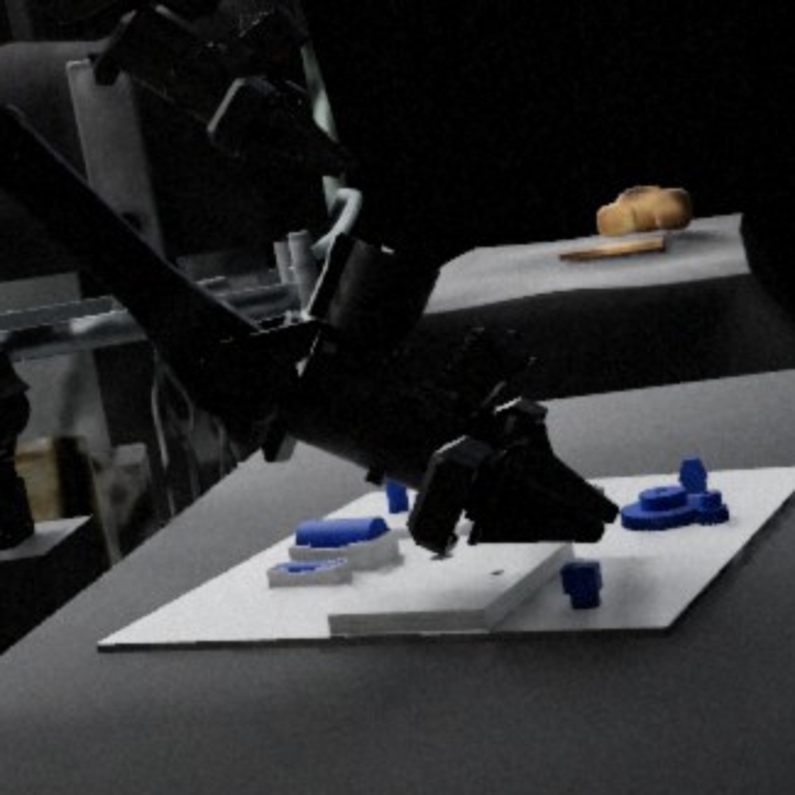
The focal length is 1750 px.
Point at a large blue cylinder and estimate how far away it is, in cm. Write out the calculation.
Pixel: (348, 529)
Endpoints: (296, 535), (388, 530)
Size in the image = sqrt((388 - 296)^2 + (535 - 530)^2) = 92 px
Physical size ≈ 6.4 cm
Depth = focal length * physical size / size in the image = 1750 * 6.4 / 92 = 121.7 cm
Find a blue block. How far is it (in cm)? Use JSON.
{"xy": [580, 598], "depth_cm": 103.2}
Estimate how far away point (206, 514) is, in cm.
149.7
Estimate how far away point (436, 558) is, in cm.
115.9
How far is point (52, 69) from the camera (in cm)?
239.7
